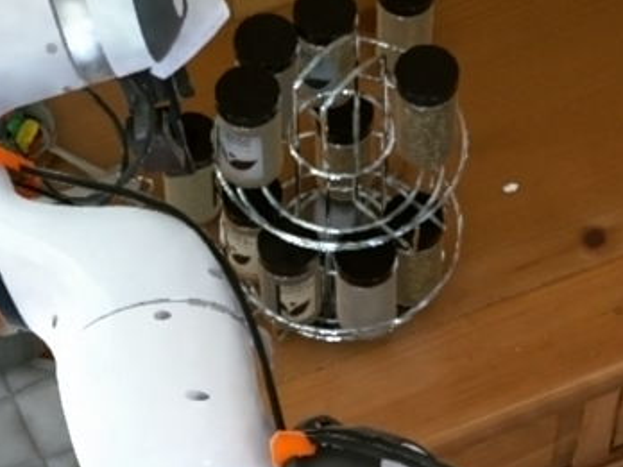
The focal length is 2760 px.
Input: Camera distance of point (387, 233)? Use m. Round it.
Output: Approximately 2.0 metres
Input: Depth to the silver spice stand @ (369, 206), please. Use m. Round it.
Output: Approximately 2.1 metres
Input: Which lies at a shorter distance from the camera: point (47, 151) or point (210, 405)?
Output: Point (210, 405)
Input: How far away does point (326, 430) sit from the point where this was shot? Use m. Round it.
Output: Approximately 1.5 metres
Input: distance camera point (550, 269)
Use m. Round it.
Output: Approximately 2.1 metres
